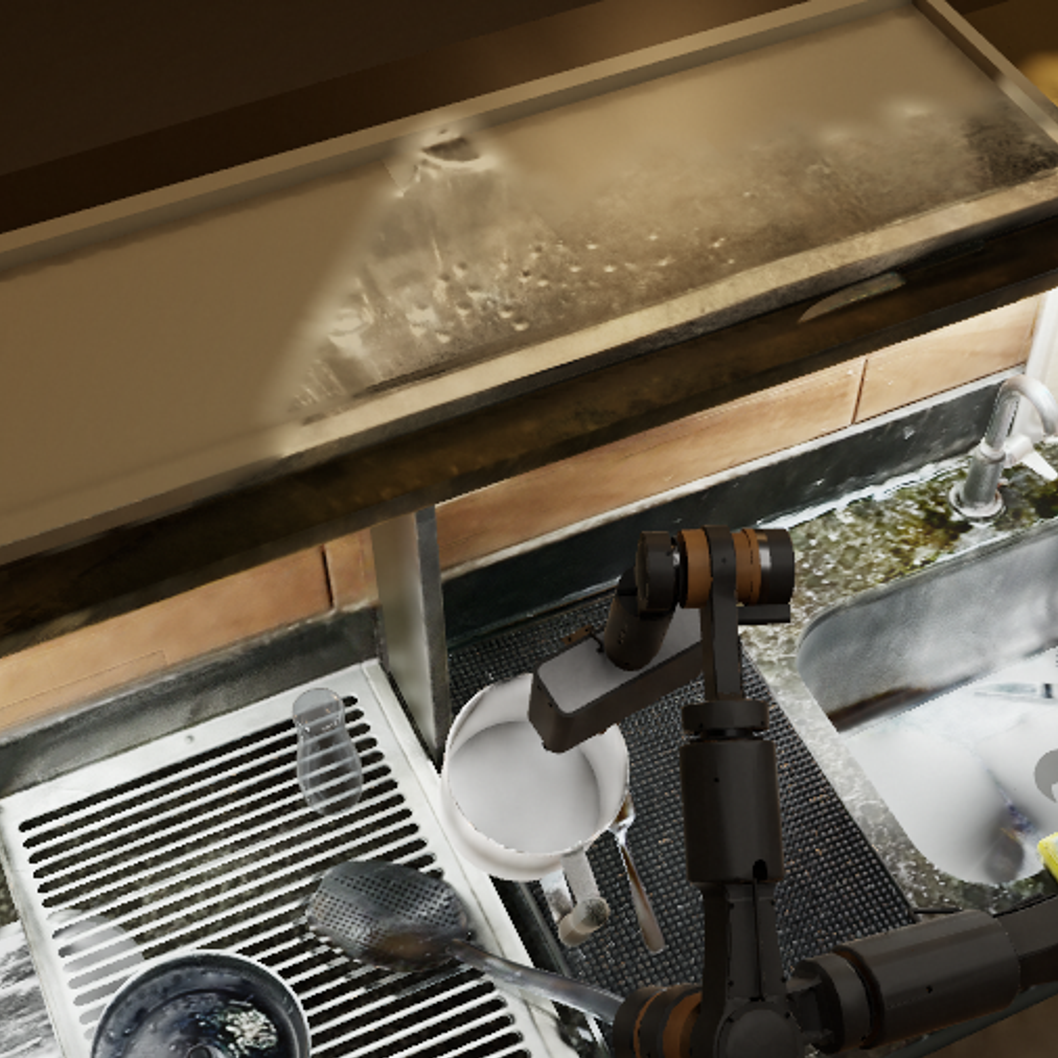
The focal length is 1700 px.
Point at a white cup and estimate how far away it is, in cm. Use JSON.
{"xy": [484, 810], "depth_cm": 143.8}
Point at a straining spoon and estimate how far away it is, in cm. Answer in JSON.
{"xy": [402, 921], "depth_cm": 150.2}
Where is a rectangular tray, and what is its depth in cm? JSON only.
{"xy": [709, 182], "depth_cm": 142.2}
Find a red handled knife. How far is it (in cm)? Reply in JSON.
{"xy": [1017, 686], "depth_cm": 186.8}
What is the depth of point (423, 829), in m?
1.56
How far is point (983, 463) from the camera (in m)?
1.74
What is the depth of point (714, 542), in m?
1.08
